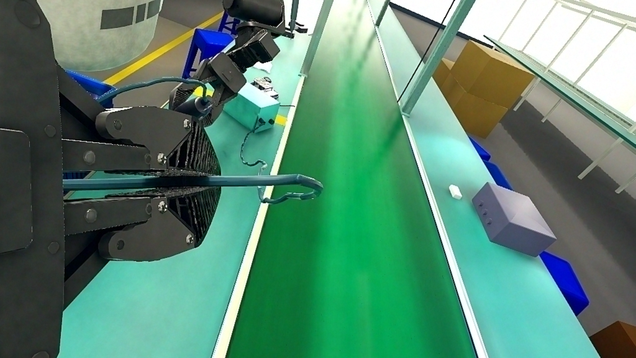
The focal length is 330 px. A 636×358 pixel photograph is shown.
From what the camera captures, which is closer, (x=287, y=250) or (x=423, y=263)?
(x=287, y=250)

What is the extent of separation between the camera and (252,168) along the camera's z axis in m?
0.907

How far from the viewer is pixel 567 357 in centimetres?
78.0

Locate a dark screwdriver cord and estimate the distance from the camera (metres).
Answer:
[274, 179], 0.169 metres

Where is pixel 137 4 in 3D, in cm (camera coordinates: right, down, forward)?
(-23.6, -22.8, 42.9)

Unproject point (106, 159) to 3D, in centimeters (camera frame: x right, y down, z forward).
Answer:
(-6.4, -0.6, 9.9)

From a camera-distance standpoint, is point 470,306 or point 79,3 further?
point 470,306

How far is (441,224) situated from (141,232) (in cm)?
100.7

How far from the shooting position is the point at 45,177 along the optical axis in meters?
0.066

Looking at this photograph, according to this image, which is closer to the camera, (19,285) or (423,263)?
(19,285)

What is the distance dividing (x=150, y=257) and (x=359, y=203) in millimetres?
869

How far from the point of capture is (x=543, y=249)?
40.70 inches

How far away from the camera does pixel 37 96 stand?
0.064 meters

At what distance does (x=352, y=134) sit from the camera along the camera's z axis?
1289 millimetres

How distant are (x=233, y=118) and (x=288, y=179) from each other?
0.957 m

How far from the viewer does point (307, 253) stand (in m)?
0.753

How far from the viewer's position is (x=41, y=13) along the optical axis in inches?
2.57

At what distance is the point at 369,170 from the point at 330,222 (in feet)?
1.103
